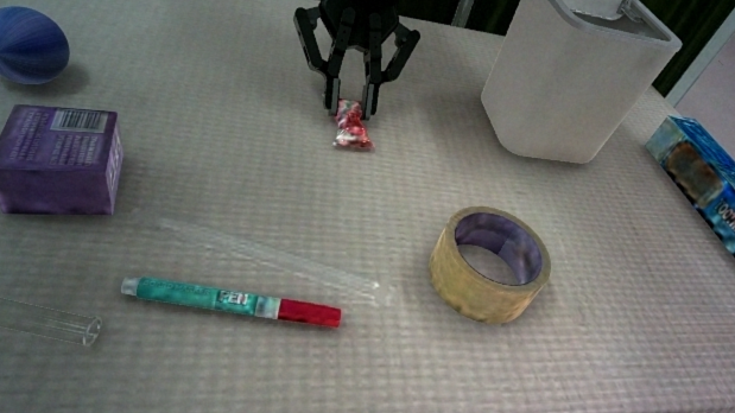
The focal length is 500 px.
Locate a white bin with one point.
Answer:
(575, 64)

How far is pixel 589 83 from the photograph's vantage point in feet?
1.65

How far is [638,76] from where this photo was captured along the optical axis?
501mm

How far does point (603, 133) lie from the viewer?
55.7cm

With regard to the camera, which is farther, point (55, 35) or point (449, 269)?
point (55, 35)

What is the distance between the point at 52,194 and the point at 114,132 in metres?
0.06

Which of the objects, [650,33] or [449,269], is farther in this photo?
[650,33]

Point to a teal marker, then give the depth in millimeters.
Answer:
(226, 298), 348 millimeters

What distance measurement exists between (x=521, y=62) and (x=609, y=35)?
0.10 meters

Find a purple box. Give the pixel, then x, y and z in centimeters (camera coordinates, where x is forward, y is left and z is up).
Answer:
(63, 182), at (36.0, 20.8, 1.7)

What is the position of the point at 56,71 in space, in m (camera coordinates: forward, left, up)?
(0.459, 0.270, 0.117)

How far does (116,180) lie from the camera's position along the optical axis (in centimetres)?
40.7

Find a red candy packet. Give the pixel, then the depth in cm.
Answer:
[358,137], 51.6 cm

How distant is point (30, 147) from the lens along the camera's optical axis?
36.2 cm

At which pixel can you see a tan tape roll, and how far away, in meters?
(466, 283), 0.378 meters

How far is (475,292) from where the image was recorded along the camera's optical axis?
37.7cm

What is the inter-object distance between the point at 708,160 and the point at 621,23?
0.20m

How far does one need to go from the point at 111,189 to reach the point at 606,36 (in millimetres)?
447

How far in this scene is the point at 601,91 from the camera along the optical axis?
1.680ft

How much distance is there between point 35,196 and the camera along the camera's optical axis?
0.36 metres

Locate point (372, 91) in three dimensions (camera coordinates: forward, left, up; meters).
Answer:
(0.528, -0.006, 0.120)

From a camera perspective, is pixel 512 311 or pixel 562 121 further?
pixel 562 121
